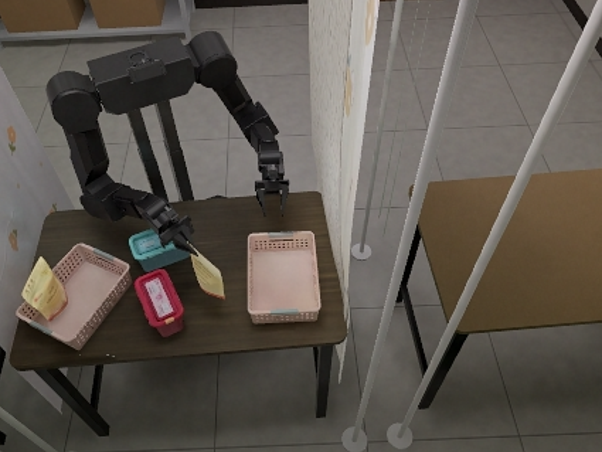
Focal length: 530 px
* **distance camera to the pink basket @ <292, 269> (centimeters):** 170
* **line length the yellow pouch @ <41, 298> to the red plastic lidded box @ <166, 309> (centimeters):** 37
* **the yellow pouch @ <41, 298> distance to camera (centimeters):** 151
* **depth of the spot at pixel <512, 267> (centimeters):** 171
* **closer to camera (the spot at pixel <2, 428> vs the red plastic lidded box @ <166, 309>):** red plastic lidded box @ <166, 309>
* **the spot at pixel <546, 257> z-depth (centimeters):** 173
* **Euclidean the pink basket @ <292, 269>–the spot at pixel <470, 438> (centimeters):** 106
